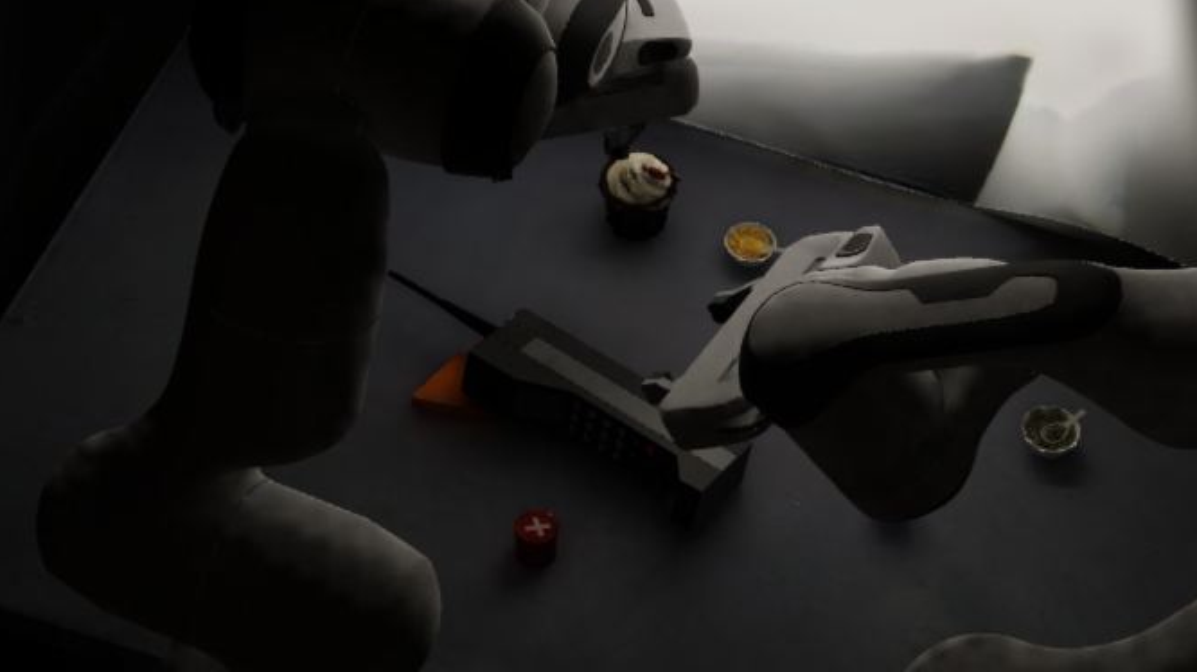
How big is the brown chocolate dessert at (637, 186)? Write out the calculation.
Physical size ~ 7.4 cm
Opposite edges: (618, 238), (650, 152)
Size in pixels = sqrt((650 - 618)**2 + (238 - 152)**2) = 92 px
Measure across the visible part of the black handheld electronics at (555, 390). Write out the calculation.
Physical size ~ 7.2 cm
Opposite edges: (535, 425), (585, 343)
Size in pixels = sqrt((585 - 535)**2 + (425 - 343)**2) = 96 px
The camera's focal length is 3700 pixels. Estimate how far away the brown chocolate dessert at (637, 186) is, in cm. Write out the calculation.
Depth = focal length * physical size / size in pixels = 3700 * 7.4 / 92 = 297.6 cm
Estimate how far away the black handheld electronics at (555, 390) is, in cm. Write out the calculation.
Depth = focal length * physical size / size in pixels = 3700 * 7.2 / 96 = 277.5 cm
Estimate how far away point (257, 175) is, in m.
2.068
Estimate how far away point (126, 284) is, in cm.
280.2
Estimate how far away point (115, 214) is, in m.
2.848
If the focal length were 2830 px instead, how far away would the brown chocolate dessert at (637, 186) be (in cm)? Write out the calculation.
Depth = focal length * physical size / size in pixels = 2830 * 7.4 / 92 = 227.6 cm
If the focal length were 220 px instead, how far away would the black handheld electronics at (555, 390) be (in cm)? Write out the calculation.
Depth = focal length * physical size / size in pixels = 220 * 7.2 / 96 = 16.5 cm
